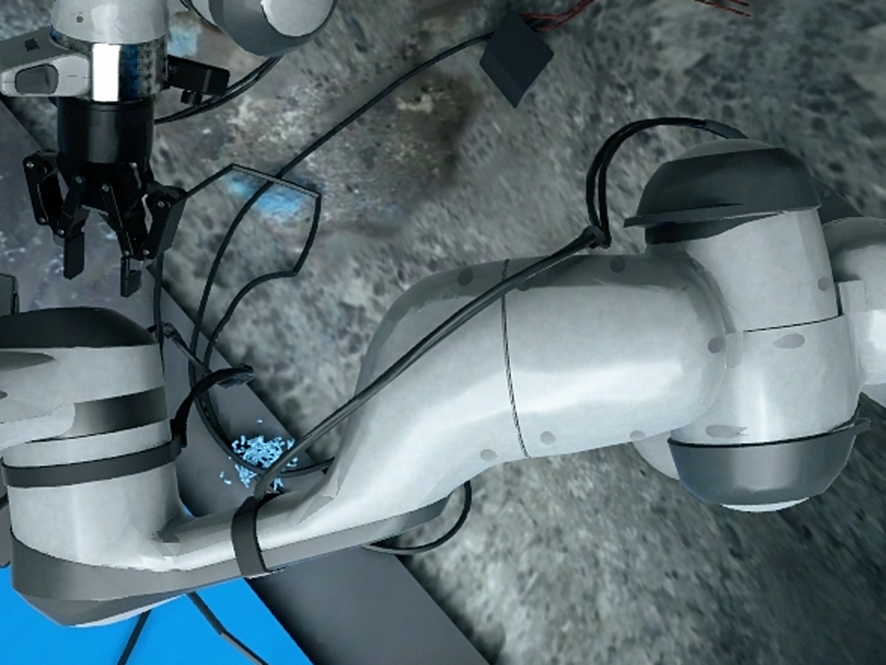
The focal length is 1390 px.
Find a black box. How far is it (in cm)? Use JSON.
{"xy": [520, 55], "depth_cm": 151.6}
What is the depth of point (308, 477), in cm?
128.4
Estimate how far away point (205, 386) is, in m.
0.887
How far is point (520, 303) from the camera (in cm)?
72.4
